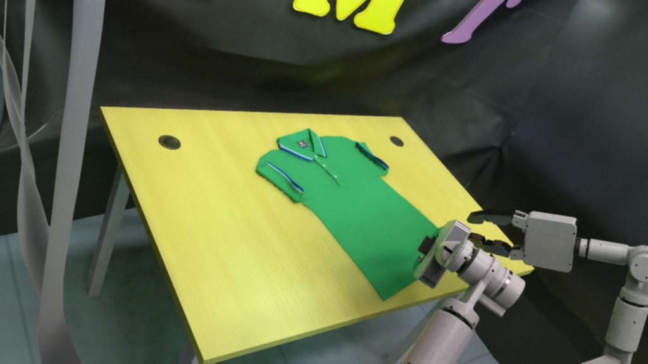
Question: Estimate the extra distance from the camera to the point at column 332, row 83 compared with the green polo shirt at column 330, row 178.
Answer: Looks like 0.9 feet.

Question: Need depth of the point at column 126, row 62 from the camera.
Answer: Depth: 5.0 feet.

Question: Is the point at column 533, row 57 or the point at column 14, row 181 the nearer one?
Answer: Should be the point at column 14, row 181.

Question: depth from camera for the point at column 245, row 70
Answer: Looks like 5.5 feet.

